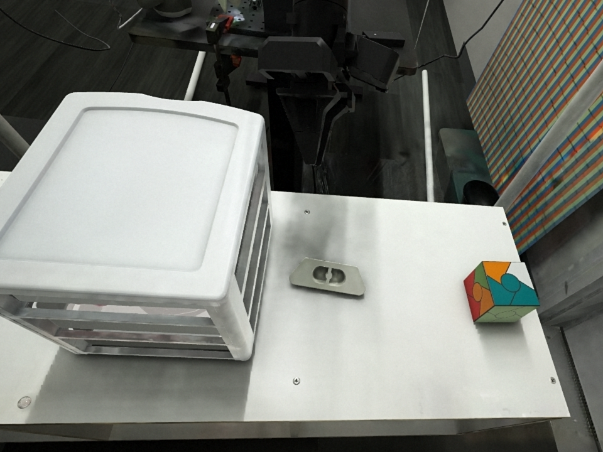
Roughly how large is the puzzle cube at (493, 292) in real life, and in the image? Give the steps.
Physical size ≈ 7.8 cm
Opposite edges: (467, 299), (532, 283)
Size in pixels = √((532 − 467)² + (299 − 283)²) = 67 px
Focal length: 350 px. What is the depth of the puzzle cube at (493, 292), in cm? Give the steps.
Depth = focal length × physical size / size in pixels = 350 × 7.8 / 67 = 40.7 cm
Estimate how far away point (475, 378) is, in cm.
40.5
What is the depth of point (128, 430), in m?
0.58
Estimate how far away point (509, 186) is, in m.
0.84
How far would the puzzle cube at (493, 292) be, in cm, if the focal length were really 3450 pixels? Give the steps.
Depth = focal length × physical size / size in pixels = 3450 × 7.8 / 67 = 401.6 cm
